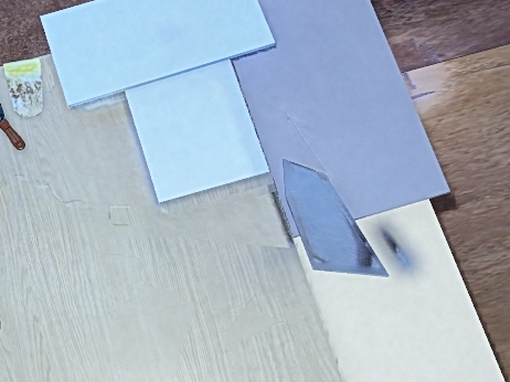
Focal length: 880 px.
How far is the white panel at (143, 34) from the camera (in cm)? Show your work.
Real span ≈ 58.7 cm
Edges: (54, 62), (257, 0)
Span in the image = √((257 − 54)² + (62 − 0)²) = 212 px
Depth = focal length × real span ÷ span in the image = 880 × 58.7 ÷ 212 = 243.7 cm
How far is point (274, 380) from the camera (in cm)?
213.0
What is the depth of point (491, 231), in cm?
327.5
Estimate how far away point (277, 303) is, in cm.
219.8
